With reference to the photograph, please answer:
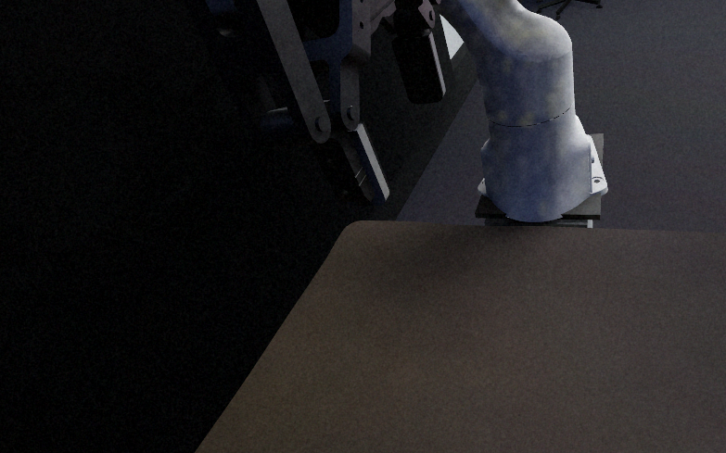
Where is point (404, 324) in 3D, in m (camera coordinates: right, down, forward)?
(0.055, 0.118, 0.486)

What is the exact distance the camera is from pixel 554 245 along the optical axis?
0.48 meters

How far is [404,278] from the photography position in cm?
54.3

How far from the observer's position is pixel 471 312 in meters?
0.46

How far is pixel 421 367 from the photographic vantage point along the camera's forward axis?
43.4 centimetres

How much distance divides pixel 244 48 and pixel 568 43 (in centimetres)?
42.0

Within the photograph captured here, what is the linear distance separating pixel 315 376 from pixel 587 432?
0.29m

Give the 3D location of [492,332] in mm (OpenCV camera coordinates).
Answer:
(146, 117, 430)

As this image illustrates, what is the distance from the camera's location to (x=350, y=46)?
0.14 m

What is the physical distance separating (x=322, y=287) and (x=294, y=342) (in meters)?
0.09

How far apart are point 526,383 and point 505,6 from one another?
39.1cm

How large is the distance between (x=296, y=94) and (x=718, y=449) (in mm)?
393

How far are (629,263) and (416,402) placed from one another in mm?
284

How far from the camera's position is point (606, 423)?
1.049 feet

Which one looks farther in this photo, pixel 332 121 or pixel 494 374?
pixel 494 374

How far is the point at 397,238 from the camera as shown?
0.61 metres

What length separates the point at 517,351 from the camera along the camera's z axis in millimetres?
401

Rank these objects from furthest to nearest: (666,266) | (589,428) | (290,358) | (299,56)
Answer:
(290,358), (666,266), (589,428), (299,56)

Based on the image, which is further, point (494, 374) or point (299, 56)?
point (494, 374)

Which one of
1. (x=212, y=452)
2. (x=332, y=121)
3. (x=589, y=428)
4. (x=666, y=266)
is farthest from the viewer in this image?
(x=212, y=452)

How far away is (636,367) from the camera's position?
34.1 cm

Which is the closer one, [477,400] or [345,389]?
[477,400]

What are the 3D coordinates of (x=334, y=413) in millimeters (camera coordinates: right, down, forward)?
(-24, 195, 437)
